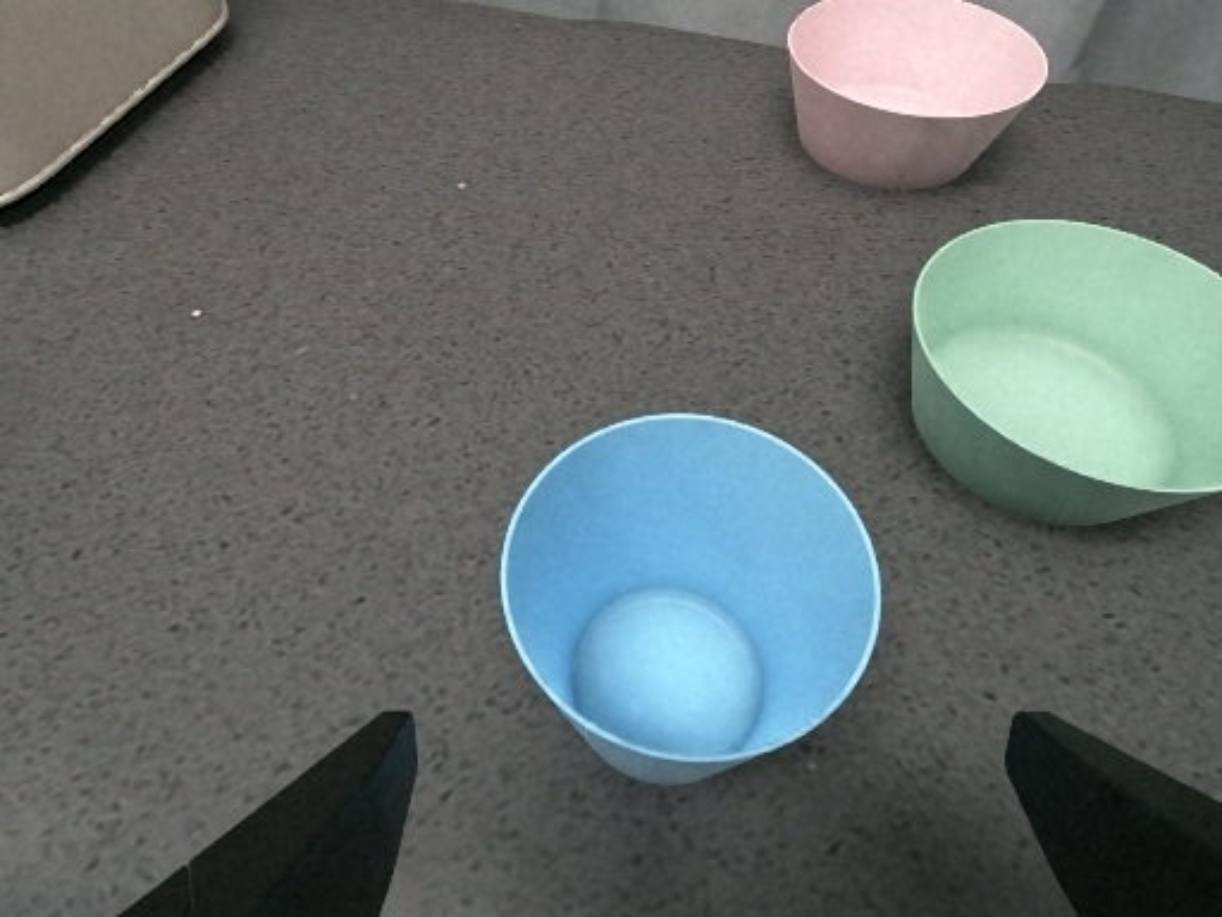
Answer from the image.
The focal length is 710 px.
(1) To pick up the blue cup, how wide is it across?
Solution: Around 7.6 centimetres.
(2) How far is the pink bowl @ (922,63) from where the picture was taken?
Solution: Around 37.0 centimetres.
(3) I'm trying to figure out if the green bowl @ (1082,368) or the blue cup is closer to the camera. Which?
Solution: The blue cup.
